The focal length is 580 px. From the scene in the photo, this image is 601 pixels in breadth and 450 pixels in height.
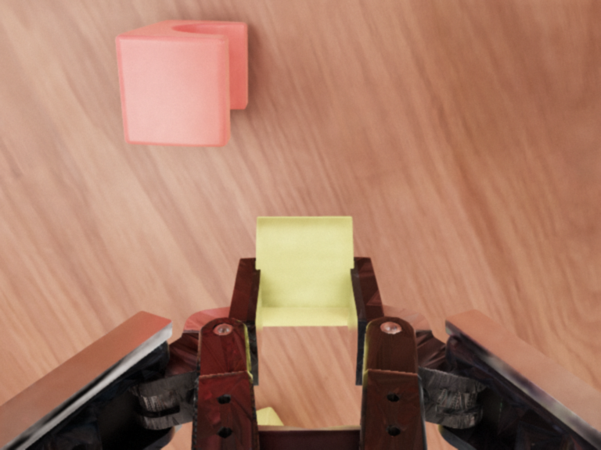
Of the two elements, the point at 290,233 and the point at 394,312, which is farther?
the point at 290,233

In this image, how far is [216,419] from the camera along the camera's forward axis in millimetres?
107

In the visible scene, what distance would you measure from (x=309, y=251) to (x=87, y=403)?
0.079 m

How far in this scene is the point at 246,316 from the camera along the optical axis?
0.150 m

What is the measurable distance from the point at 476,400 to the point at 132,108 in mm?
117

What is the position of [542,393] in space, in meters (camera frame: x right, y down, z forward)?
(0.047, 0.033, 0.114)

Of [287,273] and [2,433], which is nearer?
[2,433]

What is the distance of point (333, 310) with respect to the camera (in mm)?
175

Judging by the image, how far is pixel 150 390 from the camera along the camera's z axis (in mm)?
133

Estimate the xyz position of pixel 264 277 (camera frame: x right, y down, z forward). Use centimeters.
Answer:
(-1.1, 1.6, 17.3)

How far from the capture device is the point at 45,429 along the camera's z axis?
108 mm

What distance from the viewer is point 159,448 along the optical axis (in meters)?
0.139

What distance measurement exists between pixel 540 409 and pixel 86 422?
90mm

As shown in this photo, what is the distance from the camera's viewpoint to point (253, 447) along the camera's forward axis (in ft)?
0.330

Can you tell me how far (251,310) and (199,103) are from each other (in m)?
0.058

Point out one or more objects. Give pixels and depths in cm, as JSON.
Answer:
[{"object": "red arch block", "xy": [170, 70], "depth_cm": 15.5}]

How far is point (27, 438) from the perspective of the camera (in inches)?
4.12

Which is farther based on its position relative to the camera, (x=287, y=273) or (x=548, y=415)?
(x=287, y=273)
